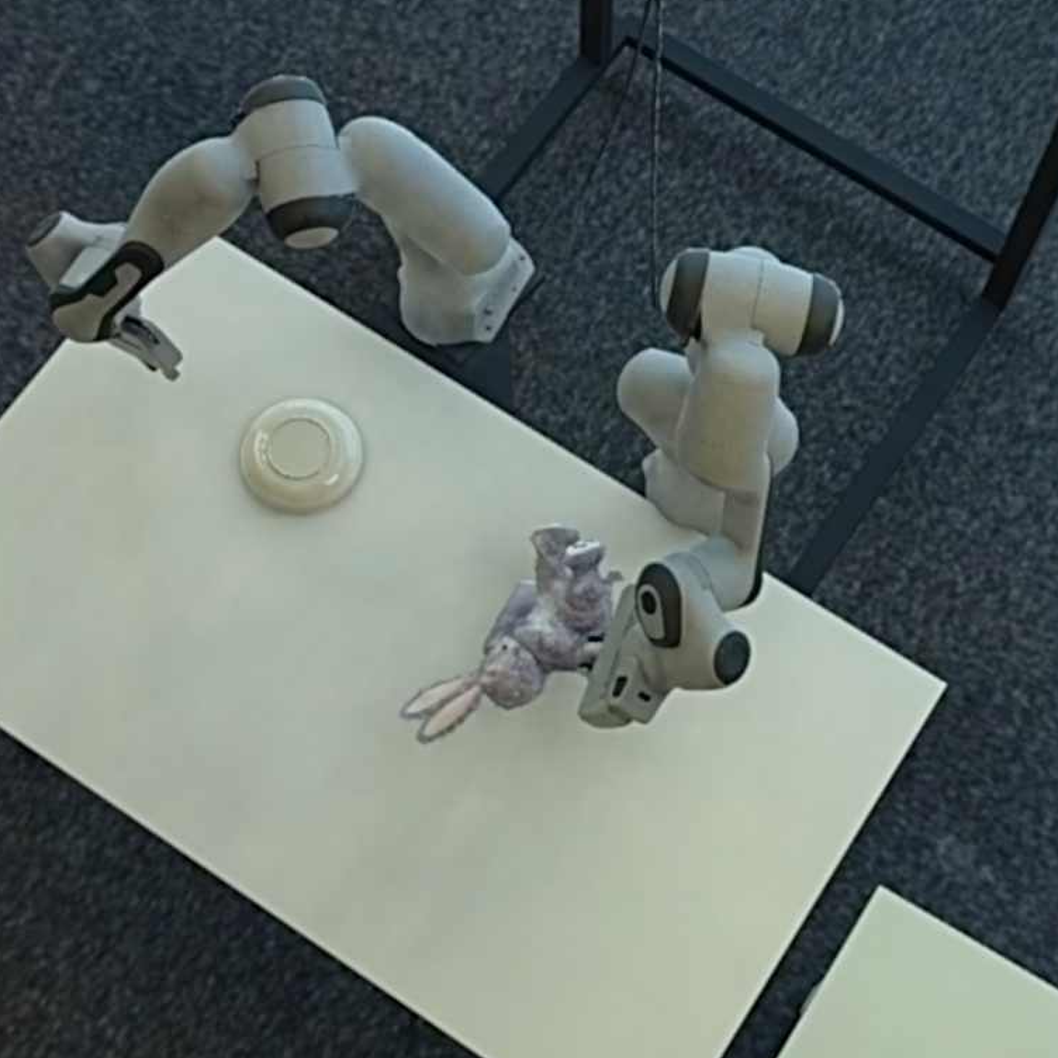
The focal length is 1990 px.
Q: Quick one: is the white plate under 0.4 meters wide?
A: yes
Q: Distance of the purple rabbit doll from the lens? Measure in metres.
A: 2.73
